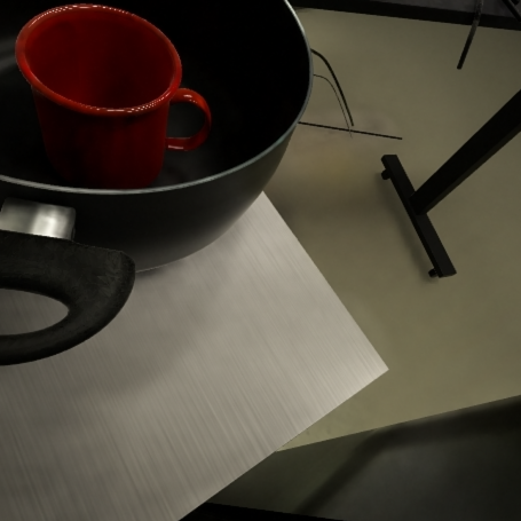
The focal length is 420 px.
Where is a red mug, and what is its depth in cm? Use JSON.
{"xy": [97, 139], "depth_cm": 24.2}
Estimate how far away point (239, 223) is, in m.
0.312
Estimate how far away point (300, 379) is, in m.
0.269
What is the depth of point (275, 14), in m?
0.281
